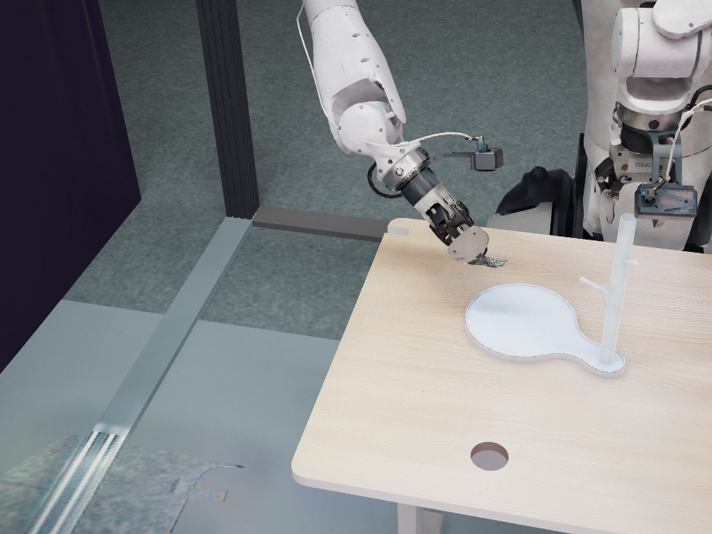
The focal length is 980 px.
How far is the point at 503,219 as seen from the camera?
2.18 metres

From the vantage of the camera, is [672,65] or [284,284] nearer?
[672,65]

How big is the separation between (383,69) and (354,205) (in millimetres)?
1414

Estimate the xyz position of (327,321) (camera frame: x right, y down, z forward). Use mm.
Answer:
(-72, 136, 2465)

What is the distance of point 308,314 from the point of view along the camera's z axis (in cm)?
248.6

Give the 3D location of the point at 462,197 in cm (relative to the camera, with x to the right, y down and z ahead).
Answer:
(31.2, -20.4, 287.8)

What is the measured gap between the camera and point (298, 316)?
2483 mm

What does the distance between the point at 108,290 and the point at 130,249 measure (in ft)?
0.60

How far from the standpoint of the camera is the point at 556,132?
3151 mm

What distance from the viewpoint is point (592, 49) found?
5.093ft

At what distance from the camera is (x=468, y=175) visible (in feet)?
9.74

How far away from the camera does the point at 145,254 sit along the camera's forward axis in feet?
8.90

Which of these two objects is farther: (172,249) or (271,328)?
(172,249)

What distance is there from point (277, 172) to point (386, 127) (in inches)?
64.43

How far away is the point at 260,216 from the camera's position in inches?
110.39

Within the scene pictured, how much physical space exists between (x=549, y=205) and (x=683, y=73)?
1.08 meters

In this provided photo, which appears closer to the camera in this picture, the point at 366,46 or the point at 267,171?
the point at 366,46
